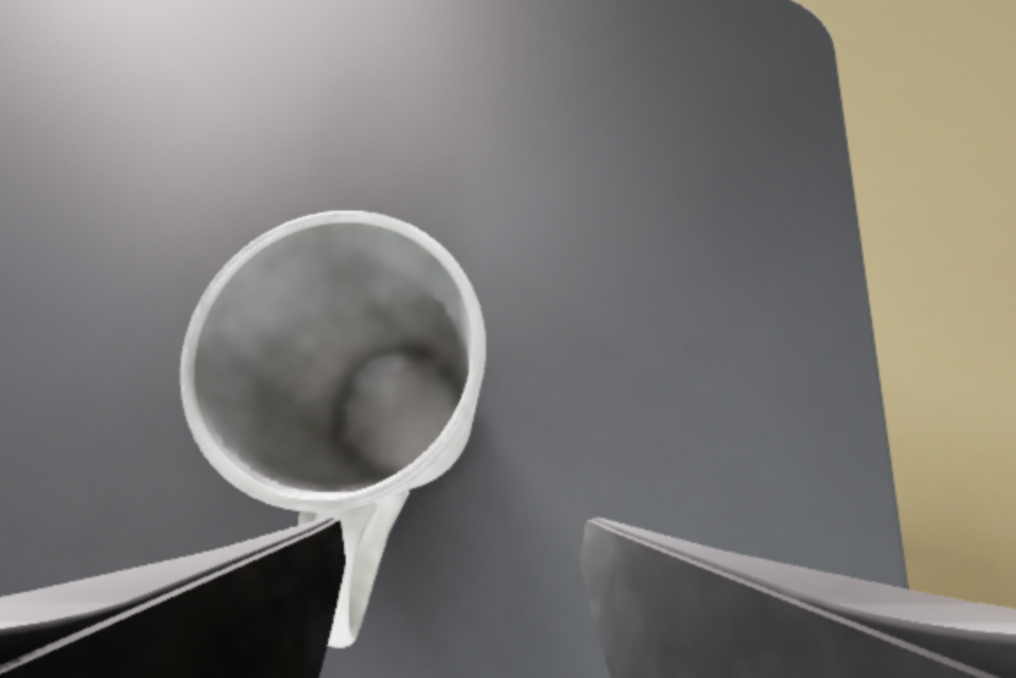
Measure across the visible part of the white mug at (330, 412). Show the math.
Physical size ≈ 8.5 cm
Opposite edges: (188, 331), (440, 475)
Size in the image = √((440 − 188)² + (475 − 331)²) = 290 px
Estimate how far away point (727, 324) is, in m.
0.265
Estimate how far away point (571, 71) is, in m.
0.328
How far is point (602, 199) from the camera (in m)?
0.295
